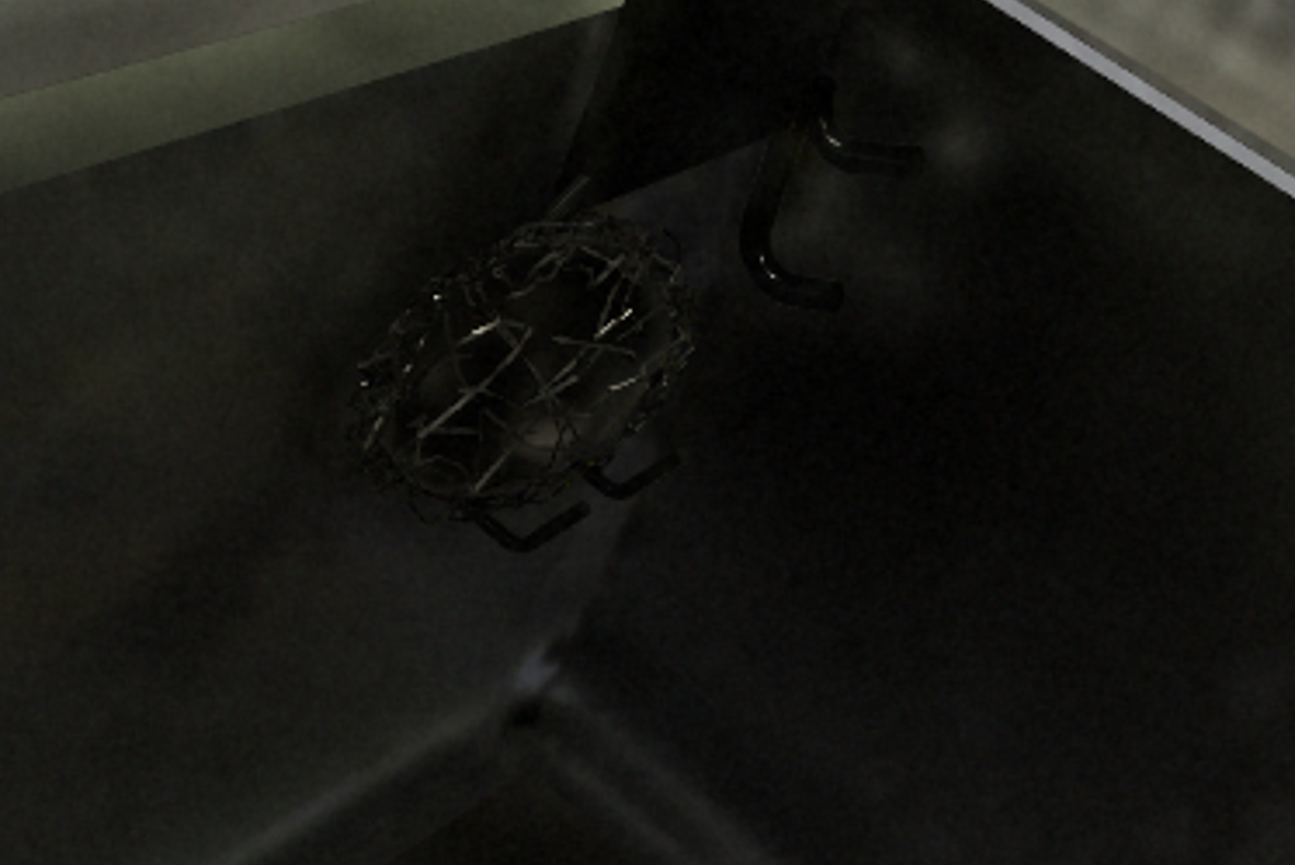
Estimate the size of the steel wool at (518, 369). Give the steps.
Physical span ≈ 6.6 cm
Endpoints: (403, 493), (655, 222)
Span in pixels = √((655 − 403)² + (493 − 222)²) = 370 px
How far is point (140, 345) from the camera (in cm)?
34.4
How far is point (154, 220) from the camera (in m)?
0.326
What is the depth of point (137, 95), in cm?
32.5
